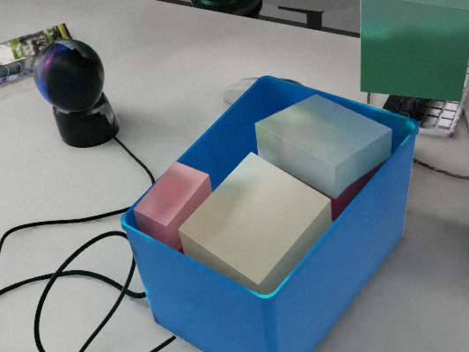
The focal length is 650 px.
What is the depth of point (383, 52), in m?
0.426
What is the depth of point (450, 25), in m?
0.388
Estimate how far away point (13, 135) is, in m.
0.964
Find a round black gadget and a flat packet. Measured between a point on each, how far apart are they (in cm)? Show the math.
Round black gadget: pixel (59, 77), depth ≈ 83.4 cm
Flat packet: pixel (3, 91), depth ≈ 106.0 cm
Offset in the image plane ≈ 13.8 cm
Depth offset = 106.0 - 83.4 = 22.6 cm
Straight-line distance = sqrt(offset in the image plane^2 + depth offset^2) = sqrt(13.8^2 + 22.6^2) = 26.5 cm
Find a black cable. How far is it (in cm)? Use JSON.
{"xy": [105, 215], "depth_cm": 78.9}
